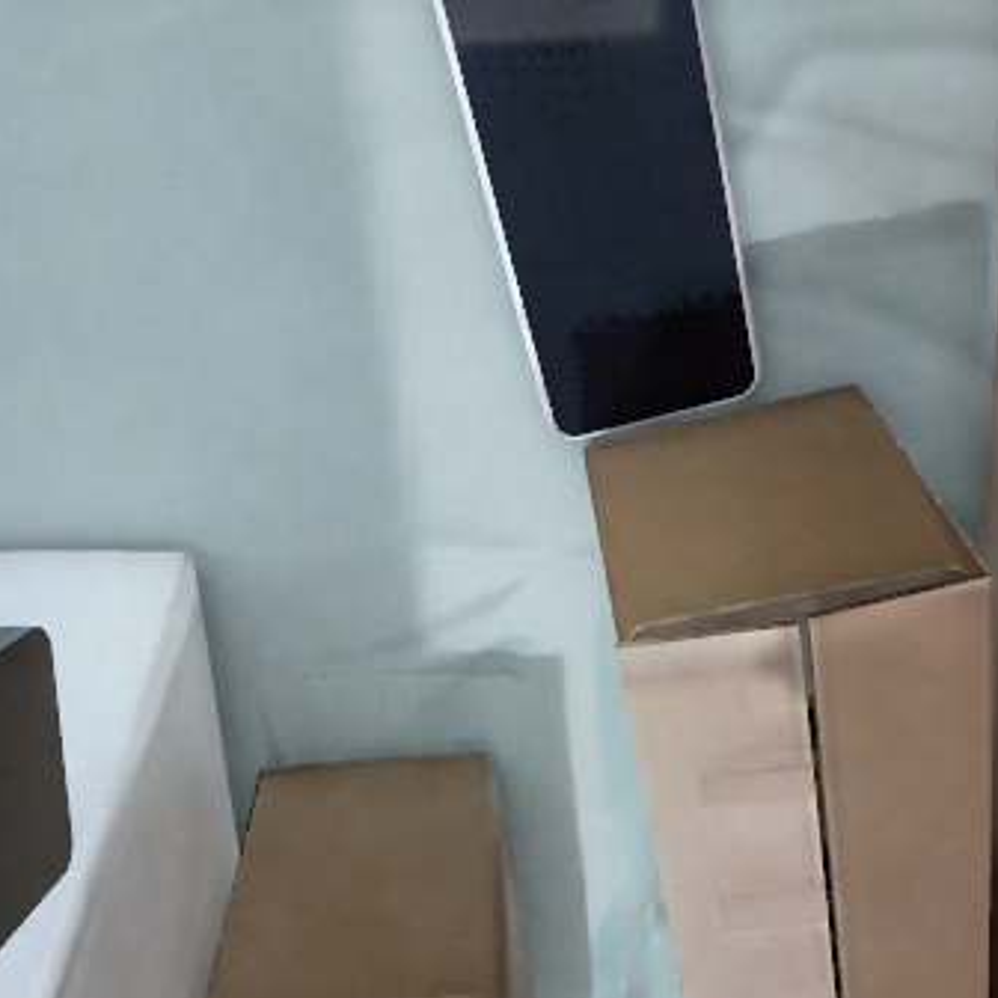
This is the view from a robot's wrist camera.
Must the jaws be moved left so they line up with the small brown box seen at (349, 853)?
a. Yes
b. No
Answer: a.
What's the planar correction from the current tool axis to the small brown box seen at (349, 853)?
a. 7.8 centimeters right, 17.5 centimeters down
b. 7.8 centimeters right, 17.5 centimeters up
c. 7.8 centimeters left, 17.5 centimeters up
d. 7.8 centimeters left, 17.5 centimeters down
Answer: d.
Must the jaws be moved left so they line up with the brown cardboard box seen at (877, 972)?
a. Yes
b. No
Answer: b.
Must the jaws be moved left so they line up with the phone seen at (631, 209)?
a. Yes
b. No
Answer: b.
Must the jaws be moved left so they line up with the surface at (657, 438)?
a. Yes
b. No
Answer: b.
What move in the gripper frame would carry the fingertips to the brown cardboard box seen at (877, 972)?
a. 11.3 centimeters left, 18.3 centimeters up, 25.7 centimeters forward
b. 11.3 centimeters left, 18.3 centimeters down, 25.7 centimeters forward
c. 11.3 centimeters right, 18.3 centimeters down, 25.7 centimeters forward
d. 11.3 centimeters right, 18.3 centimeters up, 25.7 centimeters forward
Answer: c.
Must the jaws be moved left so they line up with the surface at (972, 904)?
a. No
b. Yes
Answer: a.
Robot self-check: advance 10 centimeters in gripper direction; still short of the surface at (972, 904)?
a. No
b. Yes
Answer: b.
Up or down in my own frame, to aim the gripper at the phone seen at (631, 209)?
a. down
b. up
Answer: b.
